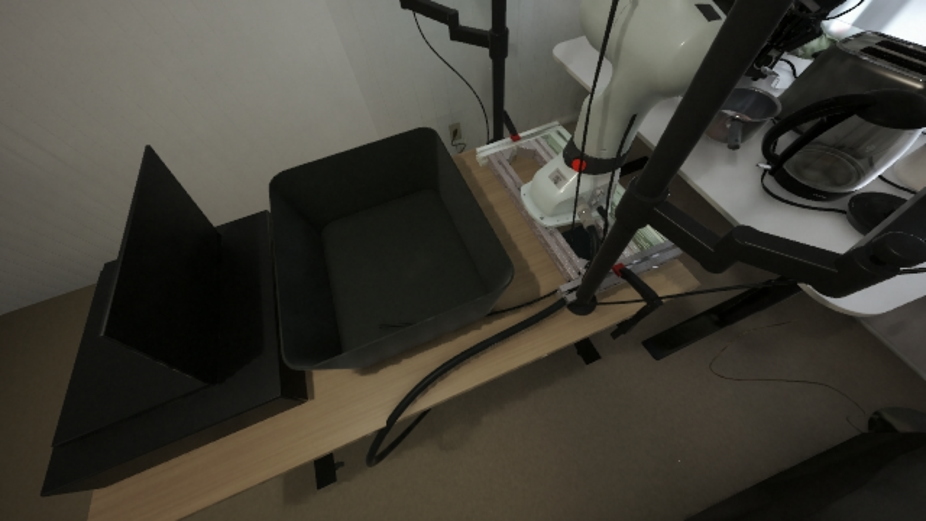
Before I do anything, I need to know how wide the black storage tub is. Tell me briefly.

My estimate is 39.3 cm.

